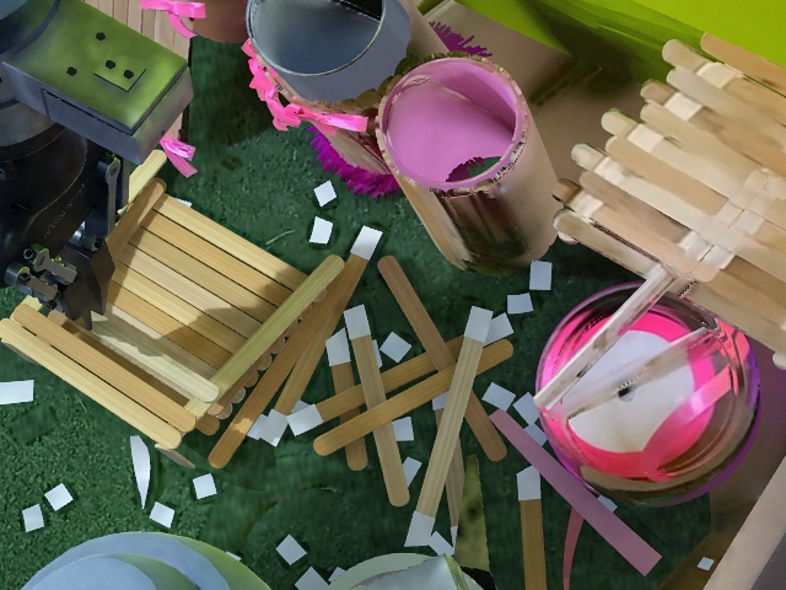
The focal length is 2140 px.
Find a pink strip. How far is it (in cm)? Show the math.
Pixel: (610, 534)
Edge pixels: (490, 415), (653, 566)
Apparent size = √((653 - 490)² + (566 - 415)²) = 222 px
Physical size ≈ 10.3 cm
Depth = focal length × physical size / apparent size = 2140 × 10.3 / 222 = 99.3 cm
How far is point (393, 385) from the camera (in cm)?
101.0
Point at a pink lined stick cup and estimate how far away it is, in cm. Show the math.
Pixel: (458, 91)
Edge pixels: (409, 201), (535, 126)
Apparent size = √((535 - 409)² + (201 - 126)²) = 147 px
Physical size ≈ 6.5 cm
Depth = focal length × physical size / apparent size = 2140 × 6.5 / 147 = 94.6 cm
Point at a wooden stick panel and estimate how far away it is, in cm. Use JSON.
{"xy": [678, 159], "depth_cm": 92.3}
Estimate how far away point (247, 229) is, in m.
1.052
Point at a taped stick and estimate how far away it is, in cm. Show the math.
Pixel: (431, 489)
Edge pixels: (416, 545), (482, 308)
Apparent size = √((482 - 416)² + (545 - 308)²) = 246 px
Physical size ≈ 11.5 cm
Depth = focal length × physical size / apparent size = 2140 × 11.5 / 246 = 100.0 cm
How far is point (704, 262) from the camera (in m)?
0.939
